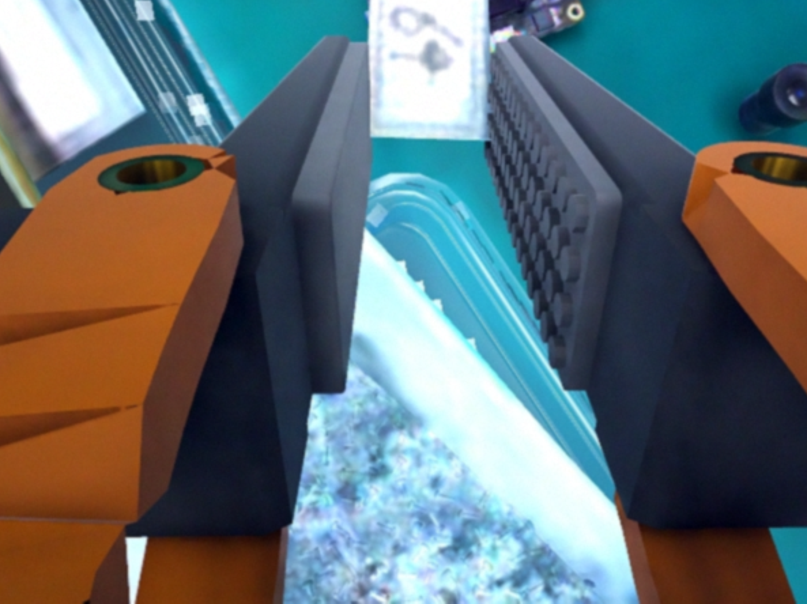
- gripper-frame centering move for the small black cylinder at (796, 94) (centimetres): right by 9; down by 1
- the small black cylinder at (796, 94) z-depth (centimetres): 15
